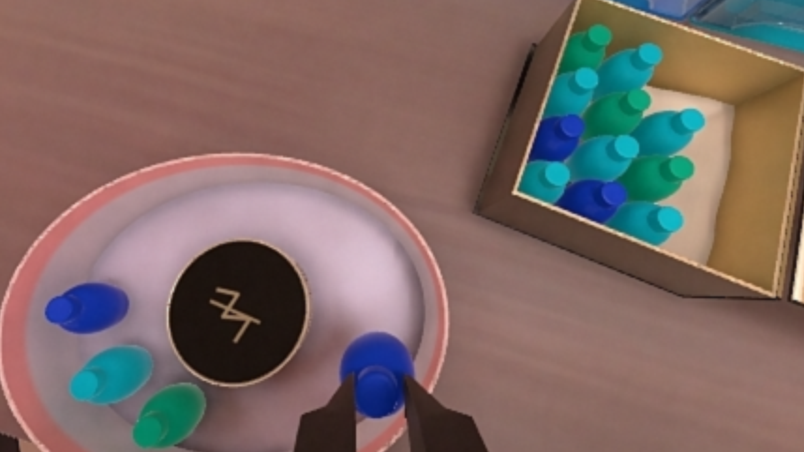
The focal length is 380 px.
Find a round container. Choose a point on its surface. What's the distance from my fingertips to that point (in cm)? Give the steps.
Where the fingertips would meet: at (376, 380), depth: about 12.3 cm
Round container: at (218, 295), depth: about 20.0 cm
Forward = object depth - fingertip depth = 20.0 - 12.3 = 7.7 cm
Right of the fingertips: about -7.8 cm
Down from the fingertips: about -0.7 cm
Distance = sqrt(forward^2 + right^2 + down^2) = sqrt(7.7^2 + (-7.8)^2 + (-0.7)^2) = 11.0 cm
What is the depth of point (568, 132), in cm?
20.0
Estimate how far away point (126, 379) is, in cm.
19.1
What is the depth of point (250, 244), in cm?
20.7
